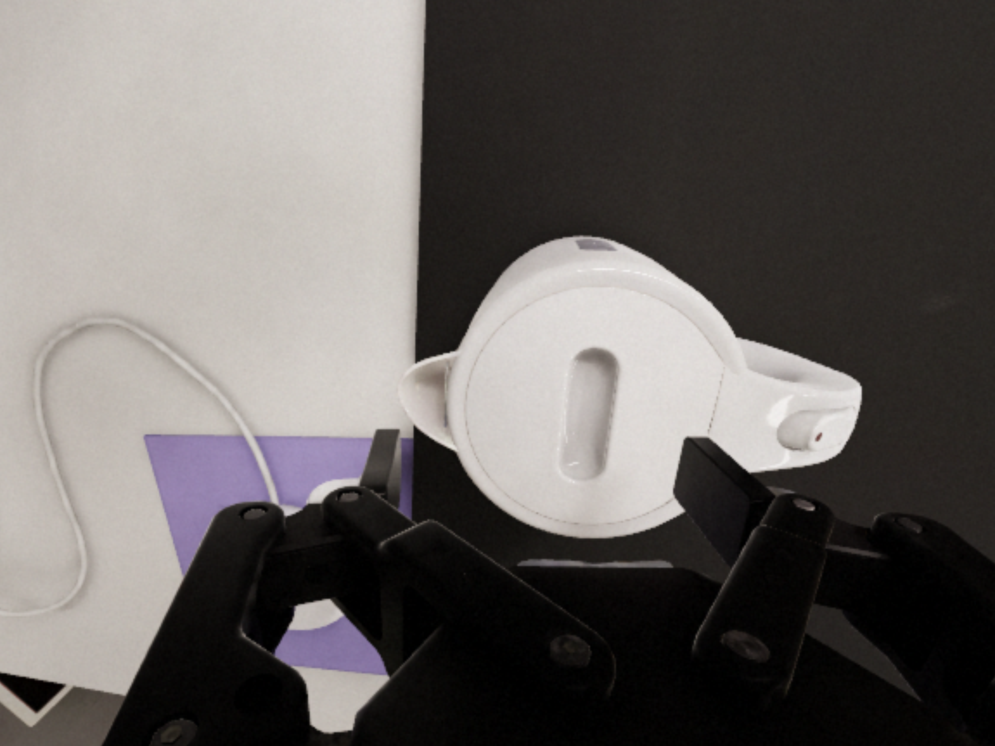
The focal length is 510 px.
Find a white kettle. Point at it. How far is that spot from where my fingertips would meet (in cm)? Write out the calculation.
Where the fingertips would meet: at (533, 441), depth: about 17.1 cm
White kettle: at (545, 359), depth: about 20.1 cm
Forward = object depth - fingertip depth = 20.1 - 17.1 = 3.0 cm
Right of the fingertips: about 1.0 cm
Down from the fingertips: about -3.1 cm
Straight-line distance = sqrt(forward^2 + right^2 + down^2) = sqrt(3.0^2 + 1.0^2 + (-3.1)^2) = 4.4 cm
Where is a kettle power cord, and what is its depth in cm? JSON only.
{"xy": [63, 495], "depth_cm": 49.8}
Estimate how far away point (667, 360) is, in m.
0.195
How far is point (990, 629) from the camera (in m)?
0.085
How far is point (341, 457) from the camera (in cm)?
43.4
